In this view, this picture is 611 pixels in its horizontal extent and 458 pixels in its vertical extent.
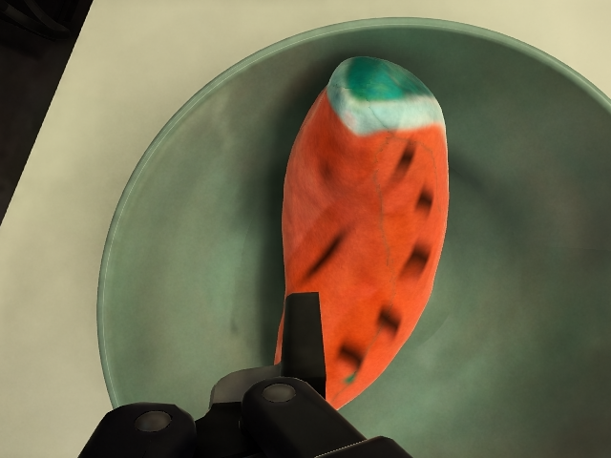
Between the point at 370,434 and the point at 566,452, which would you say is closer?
the point at 566,452

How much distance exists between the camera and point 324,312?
259 millimetres

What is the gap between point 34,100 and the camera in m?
1.06

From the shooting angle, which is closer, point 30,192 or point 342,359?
point 342,359

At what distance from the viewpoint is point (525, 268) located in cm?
29.0

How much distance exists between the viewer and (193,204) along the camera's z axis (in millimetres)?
256

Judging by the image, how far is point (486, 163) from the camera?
0.921 ft

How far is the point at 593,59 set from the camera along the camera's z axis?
0.996ft

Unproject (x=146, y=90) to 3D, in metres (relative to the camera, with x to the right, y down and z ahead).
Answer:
(-0.059, -0.052, 0.302)

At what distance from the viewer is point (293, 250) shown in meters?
0.26

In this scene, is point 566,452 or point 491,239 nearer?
point 566,452

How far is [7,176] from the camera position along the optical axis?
1.07 metres

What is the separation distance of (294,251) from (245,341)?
0.05 metres

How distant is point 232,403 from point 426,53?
13.5 cm

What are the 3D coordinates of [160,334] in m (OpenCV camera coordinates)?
(-0.045, 0.033, 0.252)

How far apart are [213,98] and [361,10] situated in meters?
0.10

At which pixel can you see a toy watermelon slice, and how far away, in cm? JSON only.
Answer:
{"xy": [373, 114], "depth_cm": 20.3}

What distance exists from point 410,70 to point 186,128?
0.07 m
